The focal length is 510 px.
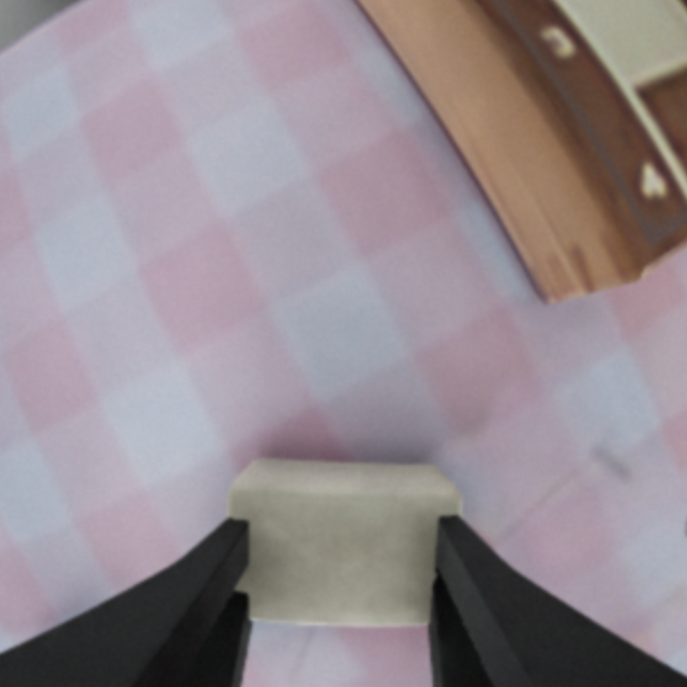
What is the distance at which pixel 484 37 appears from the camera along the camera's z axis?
77 mm

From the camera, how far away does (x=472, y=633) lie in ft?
0.215

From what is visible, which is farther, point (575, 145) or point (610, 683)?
point (575, 145)

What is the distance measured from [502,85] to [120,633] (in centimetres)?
10.5

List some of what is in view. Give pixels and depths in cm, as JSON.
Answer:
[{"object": "cream block", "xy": [374, 541], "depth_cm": 9.4}]

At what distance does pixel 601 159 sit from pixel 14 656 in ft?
0.357

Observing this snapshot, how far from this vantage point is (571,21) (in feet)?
0.240

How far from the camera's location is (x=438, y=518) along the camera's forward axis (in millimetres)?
95

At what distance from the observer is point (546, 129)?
0.076 meters

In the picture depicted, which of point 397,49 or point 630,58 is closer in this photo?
point 630,58

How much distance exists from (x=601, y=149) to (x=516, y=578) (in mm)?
70

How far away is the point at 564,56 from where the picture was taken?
73 mm

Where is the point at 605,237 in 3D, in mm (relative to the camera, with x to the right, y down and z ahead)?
(45, -17, 77)

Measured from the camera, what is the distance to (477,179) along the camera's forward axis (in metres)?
0.119

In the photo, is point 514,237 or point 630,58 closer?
point 630,58

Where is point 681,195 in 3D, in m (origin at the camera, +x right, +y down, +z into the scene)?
(0.059, -0.025, 0.072)

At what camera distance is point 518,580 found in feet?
0.219

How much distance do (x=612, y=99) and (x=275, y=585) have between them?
0.112m
